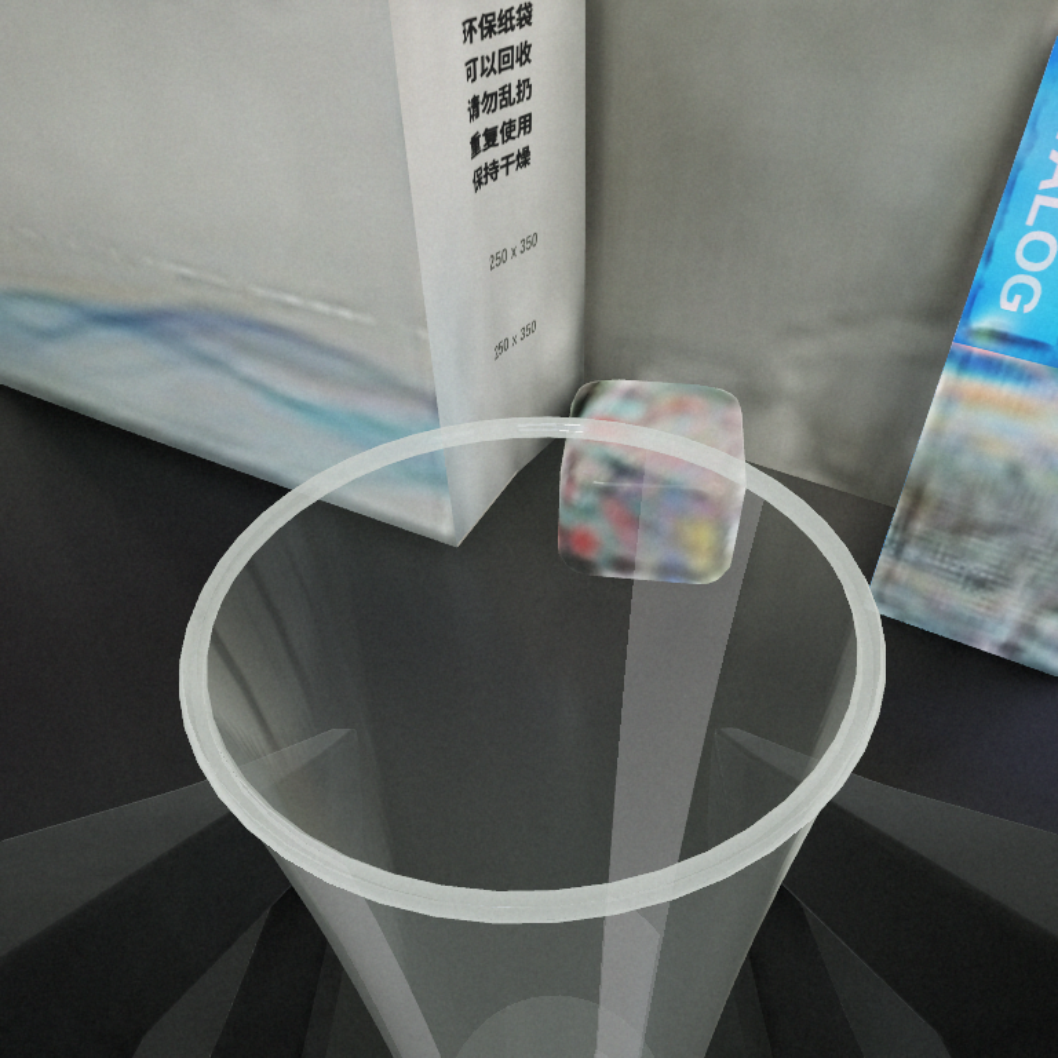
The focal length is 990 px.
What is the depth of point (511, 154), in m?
0.243
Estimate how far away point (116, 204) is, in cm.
24.7
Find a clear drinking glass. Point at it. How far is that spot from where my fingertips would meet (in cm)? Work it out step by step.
Where the fingertips would meet: at (535, 779), depth ≈ 11.4 cm
Clear drinking glass: at (456, 755), depth ≈ 10.5 cm
Ahead = object depth - fingertip depth = 10.5 - 11.4 = -0.9 cm
Right of the fingertips ≈ -0.8 cm
Down from the fingertips ≈ -0.5 cm
Straight-line distance = sqrt(ahead^2 + right^2 + down^2) = sqrt((-0.9)^2 + (-0.8)^2 + (-0.5)^2) = 1.3 cm
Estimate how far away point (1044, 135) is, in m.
0.212
